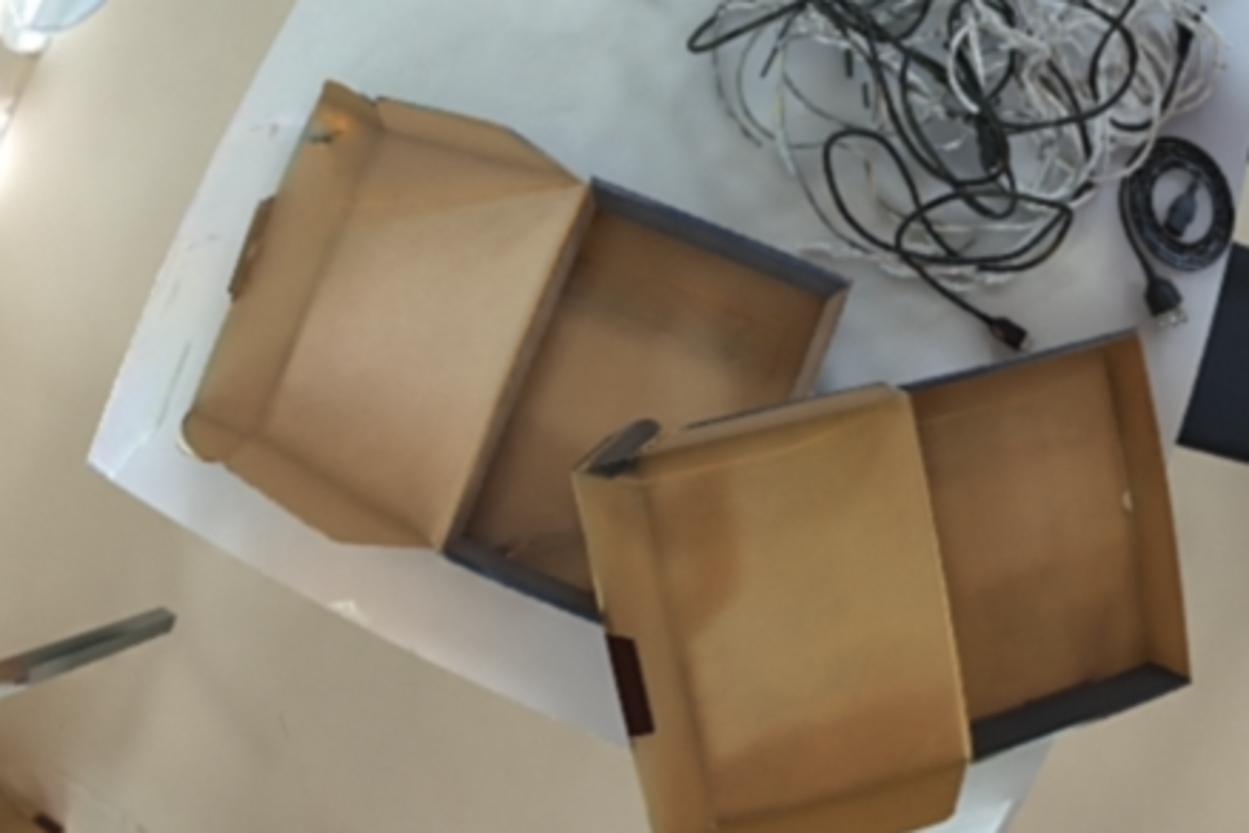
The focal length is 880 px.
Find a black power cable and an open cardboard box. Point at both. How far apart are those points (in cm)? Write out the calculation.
Black power cable: at (1147, 221), depth: about 78.0 cm
Open cardboard box: at (440, 238), depth: about 75.8 cm
Difference in the image plane: about 69.0 cm
Depth difference = 78.0 - 75.8 = 2.2 cm
Distance = sqrt(difference in the image plane^2 + depth difference^2) = sqrt(69.0^2 + 2.2^2) = 69.0 cm
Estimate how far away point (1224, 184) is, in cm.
78.3
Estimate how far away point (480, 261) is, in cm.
73.8
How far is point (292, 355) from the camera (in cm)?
78.9
